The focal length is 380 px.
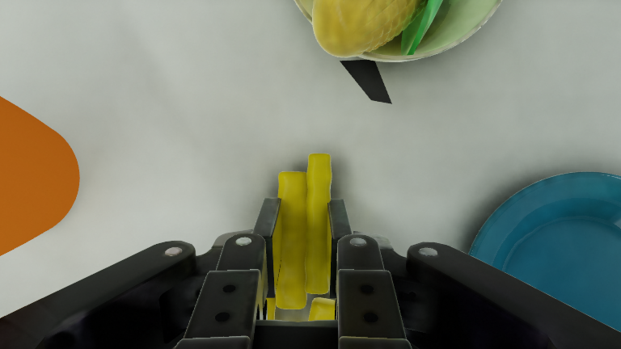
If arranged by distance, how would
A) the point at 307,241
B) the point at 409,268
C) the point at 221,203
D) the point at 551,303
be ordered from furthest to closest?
1. the point at 221,203
2. the point at 307,241
3. the point at 409,268
4. the point at 551,303

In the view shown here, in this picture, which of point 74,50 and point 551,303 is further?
point 74,50

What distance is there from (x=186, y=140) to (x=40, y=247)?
7.9 cm

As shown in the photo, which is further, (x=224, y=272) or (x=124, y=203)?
(x=124, y=203)

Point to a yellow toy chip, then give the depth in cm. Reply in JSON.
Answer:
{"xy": [316, 233], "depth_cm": 14.4}

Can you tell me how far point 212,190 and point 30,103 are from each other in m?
0.089

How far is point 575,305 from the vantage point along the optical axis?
15.9 centimetres

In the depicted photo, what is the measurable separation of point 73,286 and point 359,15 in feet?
0.340

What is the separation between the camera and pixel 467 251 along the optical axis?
164 millimetres

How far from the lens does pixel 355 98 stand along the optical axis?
16.6 centimetres

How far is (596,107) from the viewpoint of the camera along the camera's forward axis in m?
0.165

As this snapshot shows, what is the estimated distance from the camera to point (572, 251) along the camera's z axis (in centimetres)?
16.0

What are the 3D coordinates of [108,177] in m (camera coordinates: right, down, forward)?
(-0.088, 0.001, 0.166)

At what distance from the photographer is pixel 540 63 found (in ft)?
0.544

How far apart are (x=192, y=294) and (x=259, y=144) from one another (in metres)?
0.080

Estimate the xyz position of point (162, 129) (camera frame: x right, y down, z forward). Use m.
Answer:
(-0.065, -0.020, 0.167)

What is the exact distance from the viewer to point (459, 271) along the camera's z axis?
0.303 ft

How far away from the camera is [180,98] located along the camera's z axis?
0.548 ft
